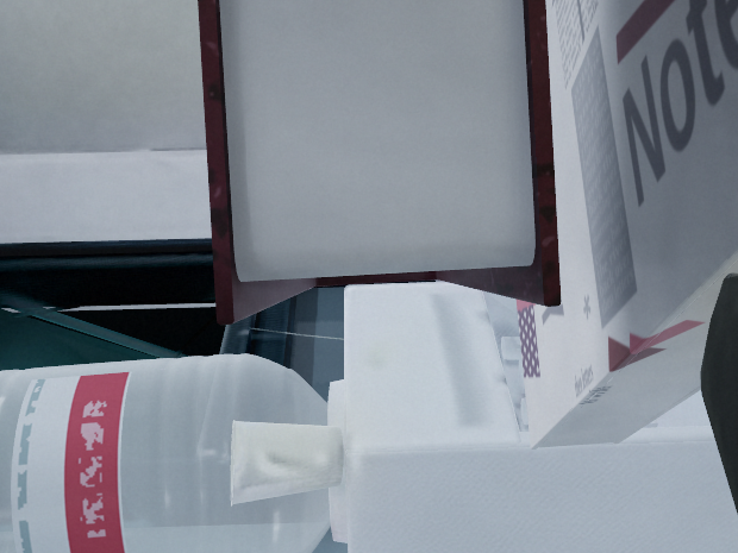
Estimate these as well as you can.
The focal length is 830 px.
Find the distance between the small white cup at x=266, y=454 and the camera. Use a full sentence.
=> The range from the camera to the small white cup at x=266, y=454 is 29.6 in.
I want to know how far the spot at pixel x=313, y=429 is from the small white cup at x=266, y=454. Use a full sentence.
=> In the real scene, the spot at pixel x=313, y=429 and the small white cup at x=266, y=454 are separated by 2.2 in, point to point.
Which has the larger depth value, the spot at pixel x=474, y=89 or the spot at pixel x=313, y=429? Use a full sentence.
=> For the spot at pixel x=474, y=89 versus the spot at pixel x=313, y=429, the deeper object is the spot at pixel x=313, y=429.
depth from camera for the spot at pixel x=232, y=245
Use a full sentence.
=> The distance from the camera to the spot at pixel x=232, y=245 is 4.0 in.
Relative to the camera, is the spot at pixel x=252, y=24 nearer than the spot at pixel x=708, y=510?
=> yep
